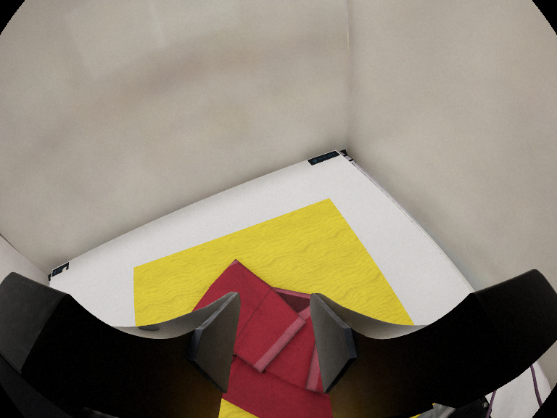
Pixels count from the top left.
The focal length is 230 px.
Compared with the fingertips, the point at (x=176, y=297) sits off to the side by eighteen centimetres left.
The point at (x=363, y=286) lies roughly twenty-seven centimetres from the fingertips.
The distance from the fingertips to the point at (x=326, y=281) is twenty-five centimetres.
The forward offset of the point at (x=176, y=297) from the gripper's fingertips along the gripper's pointing direction is thirteen centimetres.
